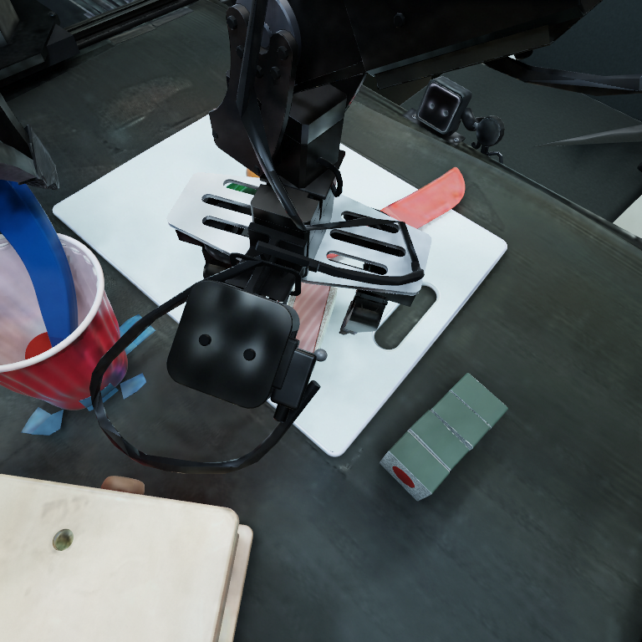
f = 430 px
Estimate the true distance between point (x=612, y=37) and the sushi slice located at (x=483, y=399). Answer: 89.5 centimetres
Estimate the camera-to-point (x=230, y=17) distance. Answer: 13.5 centimetres
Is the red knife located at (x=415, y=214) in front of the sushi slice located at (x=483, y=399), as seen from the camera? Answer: nope
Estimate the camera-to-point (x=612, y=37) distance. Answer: 81.1 centimetres
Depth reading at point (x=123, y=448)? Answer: 21.3 centimetres
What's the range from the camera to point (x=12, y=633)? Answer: 17.0 centimetres
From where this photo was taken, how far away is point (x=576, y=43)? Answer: 85.2 centimetres
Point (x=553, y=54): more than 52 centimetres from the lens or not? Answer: yep
